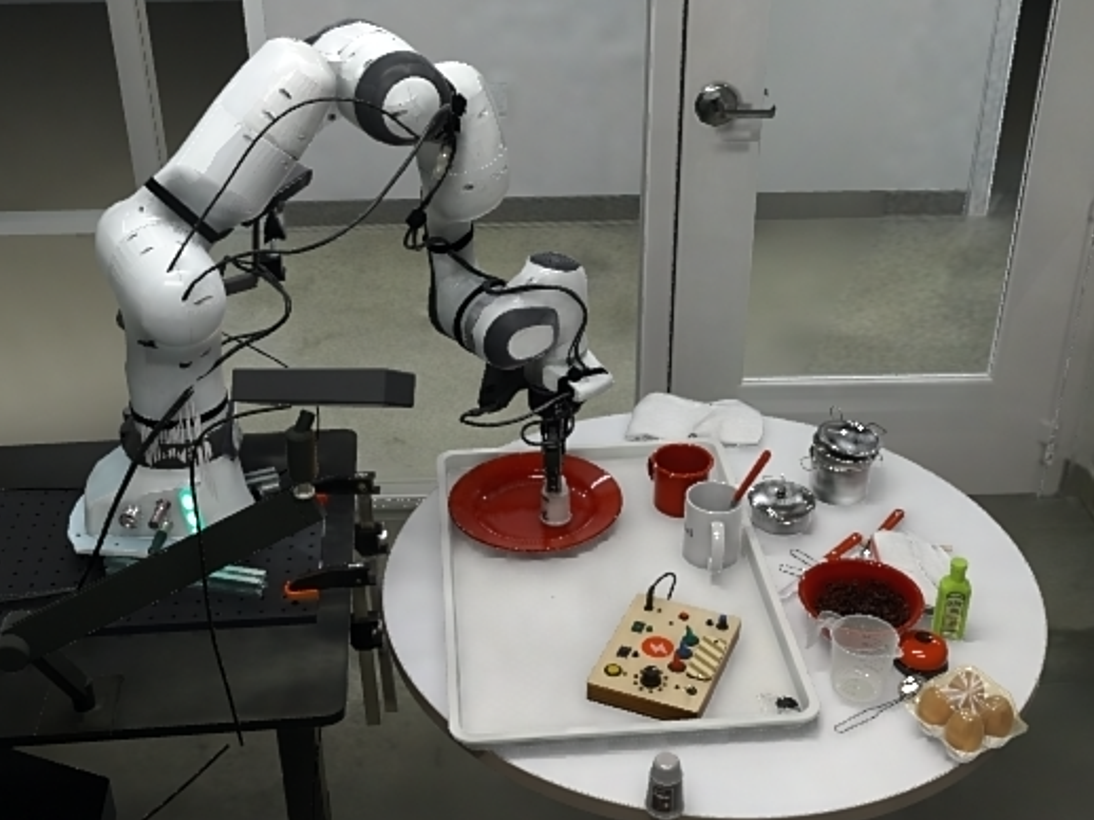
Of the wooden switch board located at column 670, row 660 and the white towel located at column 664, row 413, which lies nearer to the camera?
wooden switch board

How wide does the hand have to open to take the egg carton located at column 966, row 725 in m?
0.10

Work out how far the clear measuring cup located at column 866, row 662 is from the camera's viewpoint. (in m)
1.73

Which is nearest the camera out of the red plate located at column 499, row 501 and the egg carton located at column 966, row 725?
egg carton

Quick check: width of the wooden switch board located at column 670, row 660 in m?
0.15

